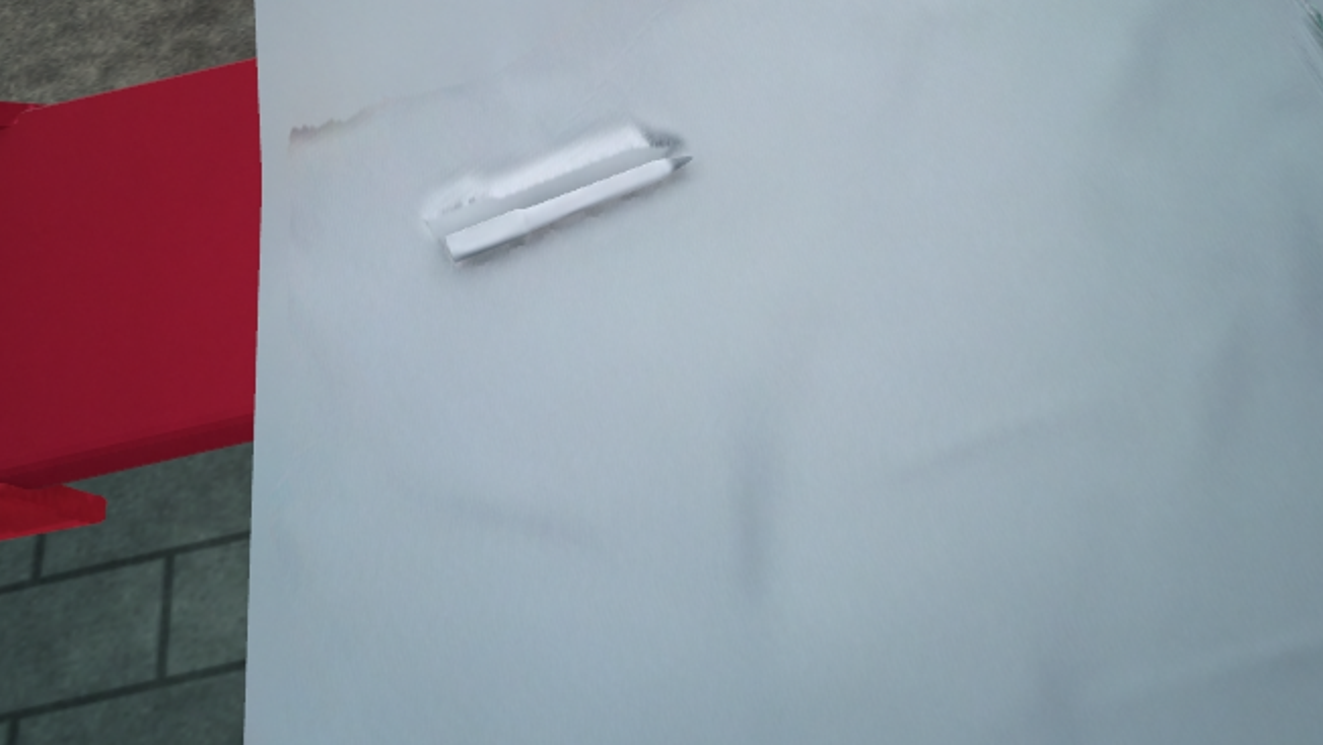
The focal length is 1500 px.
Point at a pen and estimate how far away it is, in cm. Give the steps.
Position in the image: (593, 197)
Edge pixels: (448, 250), (691, 157)
Apparent size = sqrt((691 - 448)^2 + (250 - 157)^2) = 260 px
Physical size ≈ 13.9 cm
Depth = focal length * physical size / apparent size = 1500 * 13.9 / 260 = 80.2 cm
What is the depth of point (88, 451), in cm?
103.5
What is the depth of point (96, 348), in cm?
109.4
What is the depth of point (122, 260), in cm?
115.1
